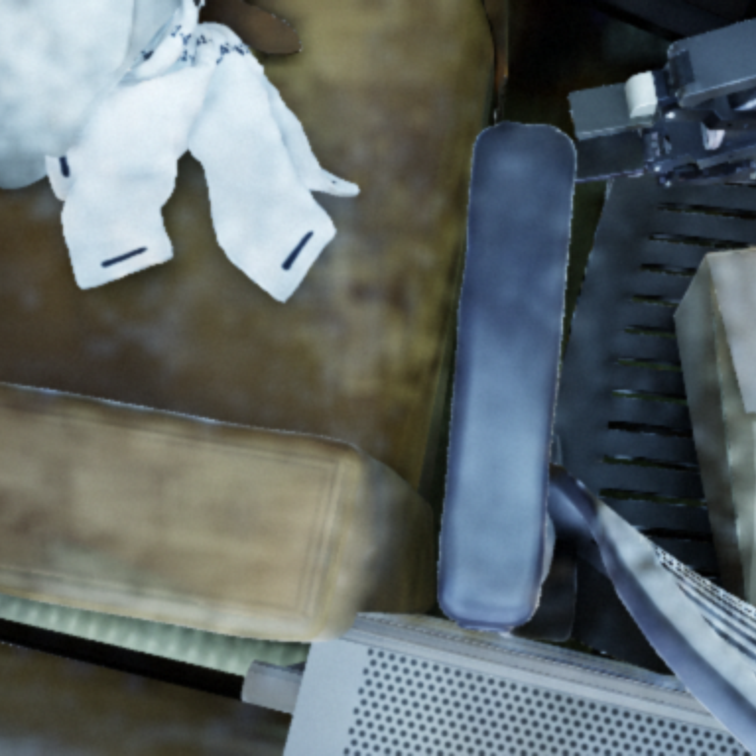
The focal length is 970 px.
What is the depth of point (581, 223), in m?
1.256
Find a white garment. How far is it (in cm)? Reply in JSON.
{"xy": [209, 63], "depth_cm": 74.7}
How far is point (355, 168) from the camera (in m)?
0.807
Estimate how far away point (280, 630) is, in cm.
49.2
